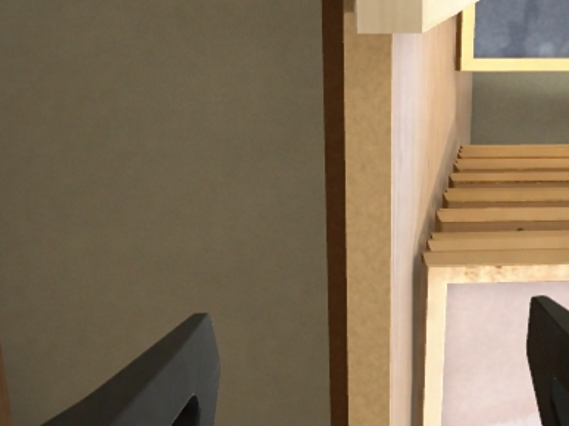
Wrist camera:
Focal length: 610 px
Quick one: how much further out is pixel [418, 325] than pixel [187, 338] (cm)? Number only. 23.0
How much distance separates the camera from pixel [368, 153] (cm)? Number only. 23.0
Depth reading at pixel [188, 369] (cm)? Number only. 10.4
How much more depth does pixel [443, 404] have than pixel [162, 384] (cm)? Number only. 22.7
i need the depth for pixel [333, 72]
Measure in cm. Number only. 44.0
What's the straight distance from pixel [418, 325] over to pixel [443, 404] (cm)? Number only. 4.2
